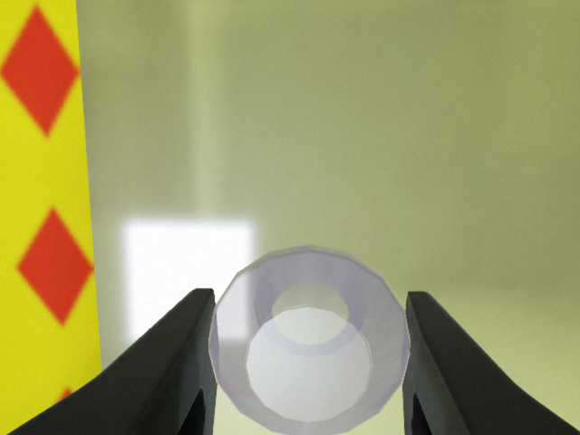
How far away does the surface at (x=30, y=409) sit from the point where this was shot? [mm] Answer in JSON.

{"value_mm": 134}

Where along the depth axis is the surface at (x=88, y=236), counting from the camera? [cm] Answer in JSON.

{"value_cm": 12.7}

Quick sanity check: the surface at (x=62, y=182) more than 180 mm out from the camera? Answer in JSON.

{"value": false}

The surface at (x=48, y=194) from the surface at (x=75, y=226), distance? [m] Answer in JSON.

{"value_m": 0.006}

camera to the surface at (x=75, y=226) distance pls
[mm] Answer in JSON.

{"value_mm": 126}

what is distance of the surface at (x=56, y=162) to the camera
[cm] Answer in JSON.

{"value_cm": 12.4}

